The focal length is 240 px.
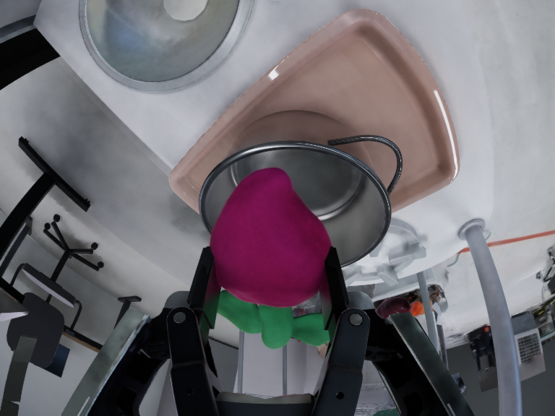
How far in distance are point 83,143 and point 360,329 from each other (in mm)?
1138

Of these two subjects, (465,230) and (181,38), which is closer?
(181,38)

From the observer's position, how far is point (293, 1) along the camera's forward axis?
0.394 ft

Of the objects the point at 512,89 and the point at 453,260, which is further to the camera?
the point at 453,260

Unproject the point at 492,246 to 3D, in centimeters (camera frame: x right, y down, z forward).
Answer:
(114.4, 20.6, 92.9)

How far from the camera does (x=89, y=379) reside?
51mm

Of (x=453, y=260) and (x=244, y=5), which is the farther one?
(x=453, y=260)

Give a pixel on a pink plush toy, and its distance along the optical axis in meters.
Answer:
(259, 284), 0.100 meters

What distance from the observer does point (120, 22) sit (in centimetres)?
15.3

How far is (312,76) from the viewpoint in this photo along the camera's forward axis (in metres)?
0.135

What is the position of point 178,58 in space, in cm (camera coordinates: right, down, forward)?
(-9.2, -14.0, 18.5)

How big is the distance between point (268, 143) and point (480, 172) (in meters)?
0.228

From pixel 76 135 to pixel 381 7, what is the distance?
1.115 m

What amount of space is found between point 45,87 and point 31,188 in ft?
1.767

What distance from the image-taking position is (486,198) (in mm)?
211

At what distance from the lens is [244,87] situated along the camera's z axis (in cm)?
17.1

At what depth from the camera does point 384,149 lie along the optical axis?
164 mm

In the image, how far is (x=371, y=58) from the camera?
0.120 m
